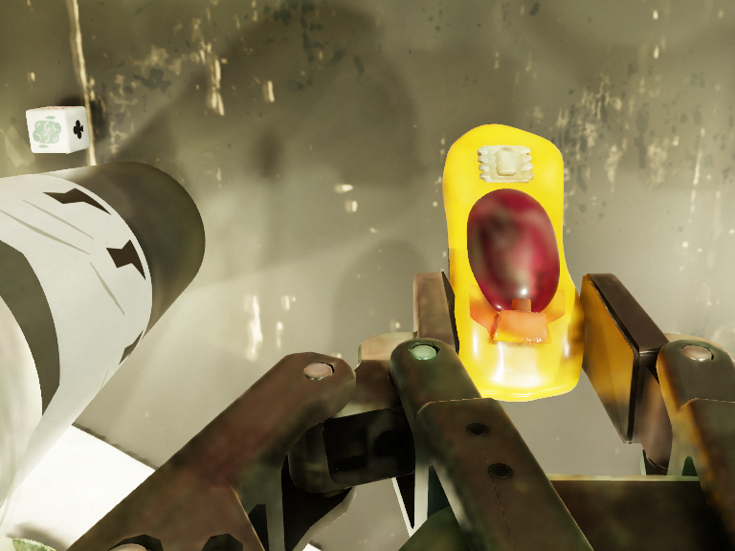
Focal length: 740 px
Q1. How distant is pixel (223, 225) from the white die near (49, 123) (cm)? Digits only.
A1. 7.3

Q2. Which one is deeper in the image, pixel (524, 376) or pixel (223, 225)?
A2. pixel (223, 225)

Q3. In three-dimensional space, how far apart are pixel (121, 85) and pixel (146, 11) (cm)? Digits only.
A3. 2.9

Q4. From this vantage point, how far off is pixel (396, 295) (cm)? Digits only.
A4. 28.5

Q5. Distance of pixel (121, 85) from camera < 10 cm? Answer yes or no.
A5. no

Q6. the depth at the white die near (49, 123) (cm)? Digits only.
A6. 26.8

